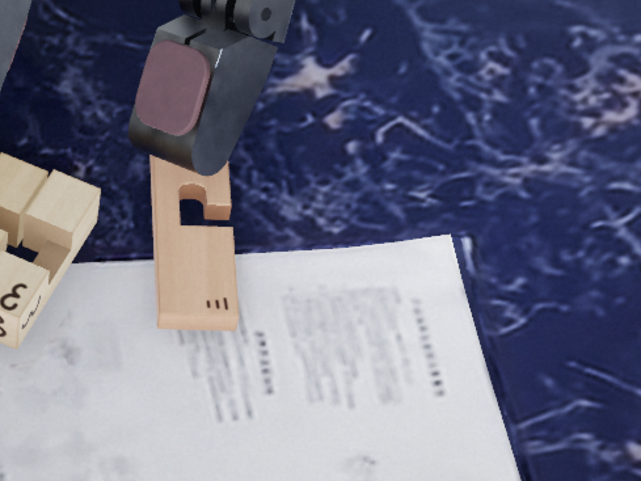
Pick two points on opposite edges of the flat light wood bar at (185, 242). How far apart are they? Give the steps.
Actual size ≈ 2.9 cm
Edges: (153, 244), (233, 241)
Size in the image = √((233 - 153)² + (244 - 241)²) = 80 px
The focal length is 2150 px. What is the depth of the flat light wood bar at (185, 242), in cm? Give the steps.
Depth = focal length · actual size / size in the image = 2150 · 2.9 / 80 = 77.9 cm
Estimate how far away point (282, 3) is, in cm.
76.4
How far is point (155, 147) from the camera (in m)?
0.770
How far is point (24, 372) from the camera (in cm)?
73.8
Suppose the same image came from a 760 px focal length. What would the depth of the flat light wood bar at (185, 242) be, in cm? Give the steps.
Depth = focal length · actual size / size in the image = 760 · 2.9 / 80 = 27.6 cm
